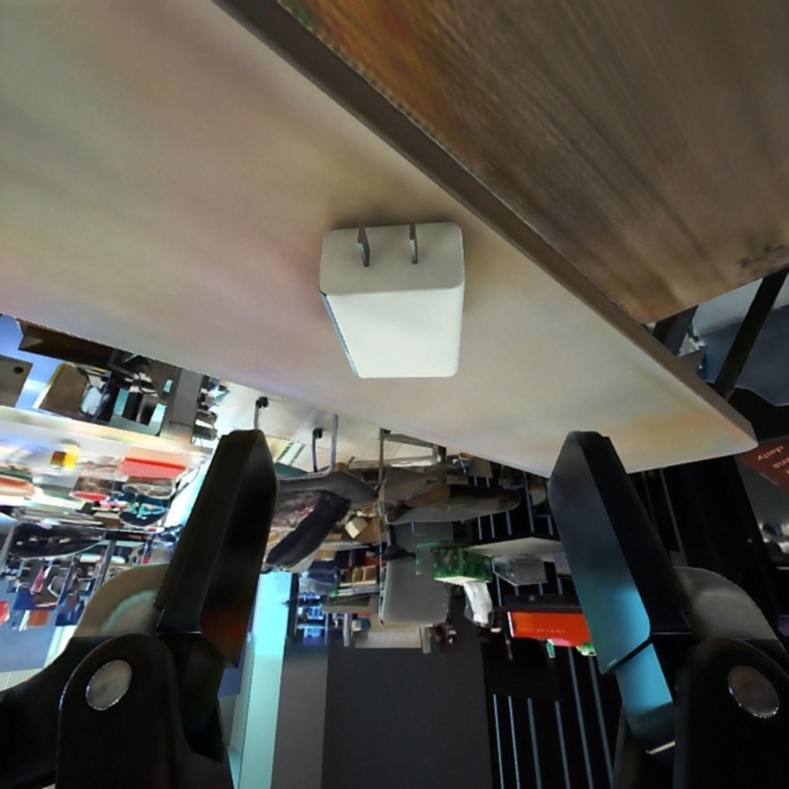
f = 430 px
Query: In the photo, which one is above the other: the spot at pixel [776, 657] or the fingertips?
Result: The fingertips.
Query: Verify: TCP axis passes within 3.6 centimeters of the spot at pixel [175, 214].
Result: No.
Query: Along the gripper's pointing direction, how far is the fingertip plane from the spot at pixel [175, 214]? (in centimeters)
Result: 5.5
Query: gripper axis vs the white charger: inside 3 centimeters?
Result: Yes.
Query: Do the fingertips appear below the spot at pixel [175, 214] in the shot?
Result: Yes.
